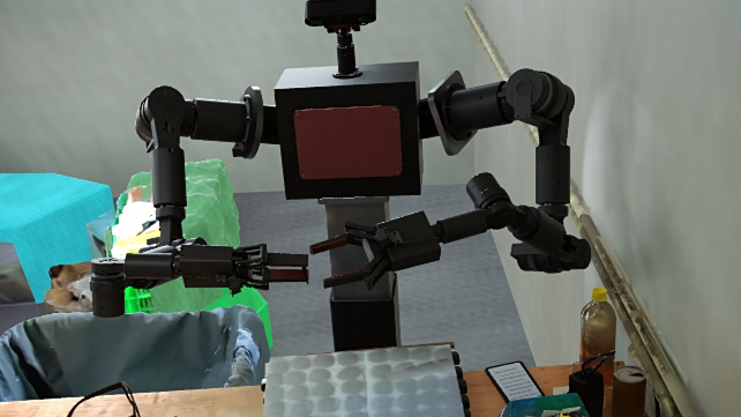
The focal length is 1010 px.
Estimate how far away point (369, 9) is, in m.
2.141
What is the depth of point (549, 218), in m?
2.017
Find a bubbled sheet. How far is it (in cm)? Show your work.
Position in the image: (328, 404)
Edges: (264, 397), (459, 385)
Size in the image = √((459 - 264)² + (397 - 385)²) = 195 px
True size ≈ 39.3 cm
Distance = focal length · true size / size in the image = 1010 · 39.3 / 195 = 203.6 cm
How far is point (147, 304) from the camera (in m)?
3.698
